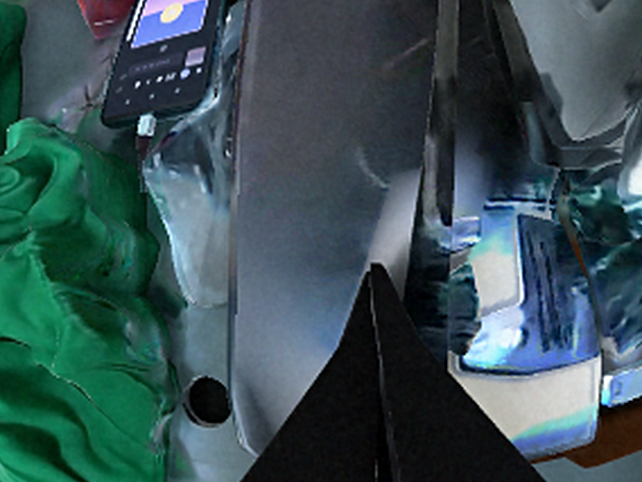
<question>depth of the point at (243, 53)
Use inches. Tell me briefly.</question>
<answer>The point at (243, 53) sits 5.5 inches from the camera.</answer>
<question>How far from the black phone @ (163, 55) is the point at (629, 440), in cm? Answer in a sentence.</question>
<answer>The distance from the point at (629, 440) to the black phone @ (163, 55) is 30.7 centimetres.</answer>
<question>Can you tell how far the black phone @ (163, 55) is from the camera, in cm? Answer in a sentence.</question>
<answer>Along the camera's viewing axis, the black phone @ (163, 55) is 22.1 centimetres out.</answer>
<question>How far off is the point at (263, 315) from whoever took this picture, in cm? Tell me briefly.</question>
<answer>The depth of the point at (263, 315) is 11.9 centimetres.</answer>
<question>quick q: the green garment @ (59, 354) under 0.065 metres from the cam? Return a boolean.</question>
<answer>False</answer>
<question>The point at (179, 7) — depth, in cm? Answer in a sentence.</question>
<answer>Seen from the camera, the point at (179, 7) lies at a depth of 22.9 centimetres.</answer>
